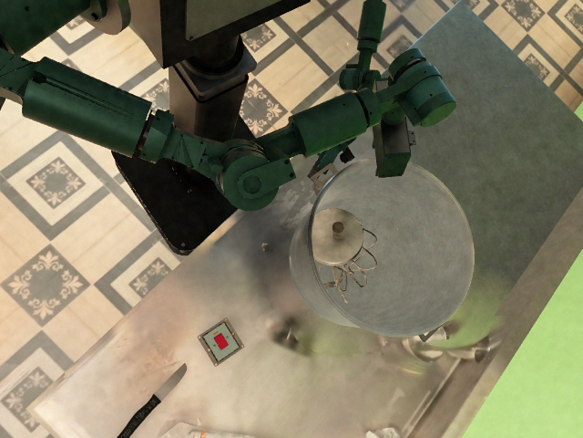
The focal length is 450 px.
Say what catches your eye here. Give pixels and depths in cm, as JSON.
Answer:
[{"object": "black handled knife", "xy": [137, 419], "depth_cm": 99.3}, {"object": "wire whisk", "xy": [346, 233], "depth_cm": 93.0}]

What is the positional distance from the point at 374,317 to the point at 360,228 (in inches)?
11.08

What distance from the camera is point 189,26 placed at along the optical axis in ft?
2.235

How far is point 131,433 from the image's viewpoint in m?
0.986

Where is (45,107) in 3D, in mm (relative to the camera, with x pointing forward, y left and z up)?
(444, 244, 110)

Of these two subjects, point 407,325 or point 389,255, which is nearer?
point 407,325

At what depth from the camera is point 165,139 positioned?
484mm

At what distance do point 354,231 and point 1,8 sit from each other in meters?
0.679

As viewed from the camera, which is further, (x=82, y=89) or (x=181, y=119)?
(x=181, y=119)

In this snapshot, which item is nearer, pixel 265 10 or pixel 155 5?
pixel 155 5

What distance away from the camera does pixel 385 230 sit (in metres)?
1.172

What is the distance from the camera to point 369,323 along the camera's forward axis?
1.061m

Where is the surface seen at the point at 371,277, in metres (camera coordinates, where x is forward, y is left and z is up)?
(1.192, -0.212, -0.156)

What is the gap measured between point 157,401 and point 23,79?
0.790 metres

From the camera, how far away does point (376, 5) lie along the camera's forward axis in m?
1.096

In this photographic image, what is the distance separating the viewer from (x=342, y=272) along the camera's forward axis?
1199mm

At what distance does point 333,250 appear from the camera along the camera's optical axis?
36.21 inches

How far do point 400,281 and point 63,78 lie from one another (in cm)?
90.5
